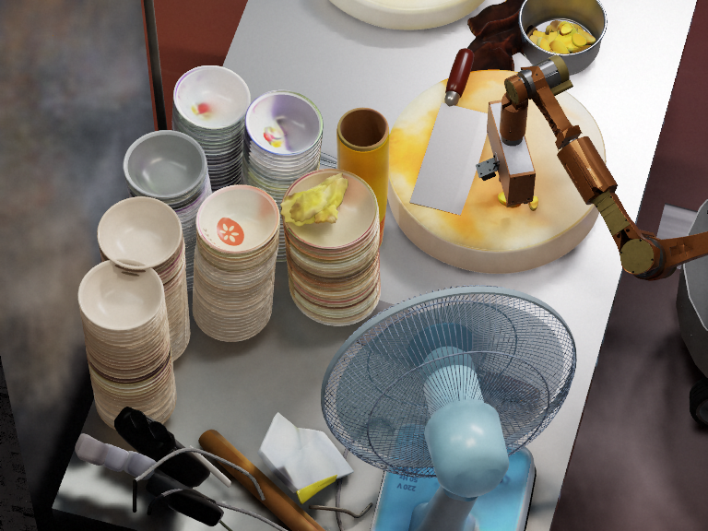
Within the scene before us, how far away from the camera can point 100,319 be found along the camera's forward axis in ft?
14.129

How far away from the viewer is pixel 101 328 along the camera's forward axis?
4.284 meters

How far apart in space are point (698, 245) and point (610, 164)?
0.487 meters

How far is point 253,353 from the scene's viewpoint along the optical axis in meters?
4.648

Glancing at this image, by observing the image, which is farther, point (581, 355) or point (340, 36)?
point (340, 36)

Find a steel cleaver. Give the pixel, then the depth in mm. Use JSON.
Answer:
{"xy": [458, 143], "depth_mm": 4771}

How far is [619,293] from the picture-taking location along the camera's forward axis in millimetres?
5670

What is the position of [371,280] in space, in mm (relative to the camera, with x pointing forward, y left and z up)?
(4568, -28, -25)

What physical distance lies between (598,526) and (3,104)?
6.557ft

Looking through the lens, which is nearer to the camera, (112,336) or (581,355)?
(112,336)

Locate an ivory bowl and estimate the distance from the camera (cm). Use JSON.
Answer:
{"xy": [252, 210], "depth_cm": 448.1}

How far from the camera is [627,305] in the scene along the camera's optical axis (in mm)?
5654

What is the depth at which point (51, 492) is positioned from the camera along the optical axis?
14.988 feet

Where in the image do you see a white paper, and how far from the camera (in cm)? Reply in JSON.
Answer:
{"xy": [282, 442], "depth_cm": 446.2}

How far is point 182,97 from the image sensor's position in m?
4.593

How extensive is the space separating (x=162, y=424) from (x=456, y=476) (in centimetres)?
54.9

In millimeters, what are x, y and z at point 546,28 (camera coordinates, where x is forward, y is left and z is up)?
(4973, -343, 424)

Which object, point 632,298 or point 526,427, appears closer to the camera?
point 526,427

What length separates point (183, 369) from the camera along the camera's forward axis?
463.2 centimetres

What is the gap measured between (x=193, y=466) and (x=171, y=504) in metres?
0.161
